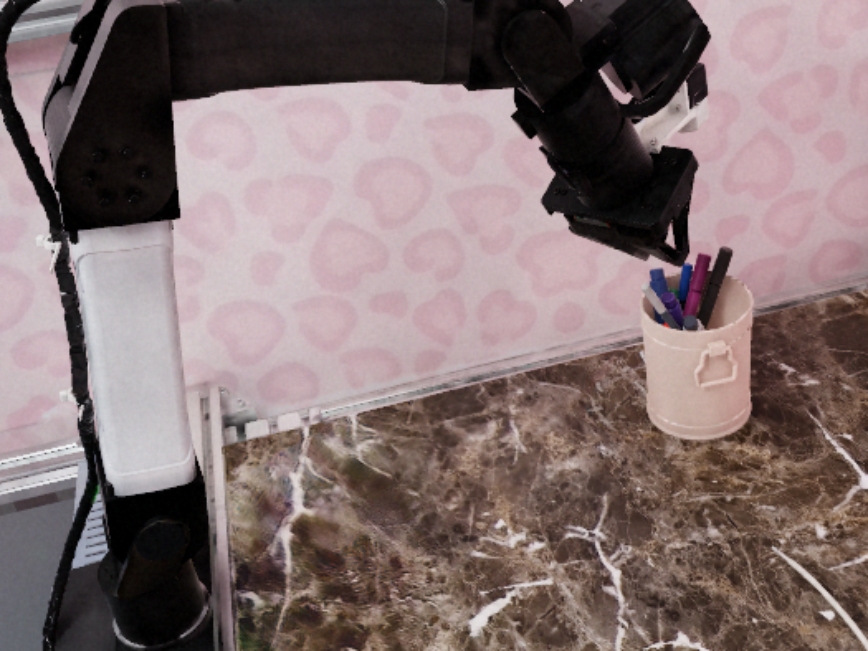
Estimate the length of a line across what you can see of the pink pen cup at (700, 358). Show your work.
Physical span ≈ 8.7 cm
Opposite edges: (644, 362), (750, 355)
Span in the image = √((750 - 644)² + (362 - 355)²) = 106 px
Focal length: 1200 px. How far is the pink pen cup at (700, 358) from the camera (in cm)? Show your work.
Depth = focal length · physical span / span in the image = 1200 · 8.7 / 106 = 98.5 cm
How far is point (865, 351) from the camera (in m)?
1.094
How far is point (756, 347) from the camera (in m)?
1.116
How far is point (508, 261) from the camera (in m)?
1.170
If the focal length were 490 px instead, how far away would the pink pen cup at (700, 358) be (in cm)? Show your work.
Depth = focal length · physical span / span in the image = 490 · 8.7 / 106 = 40.2 cm
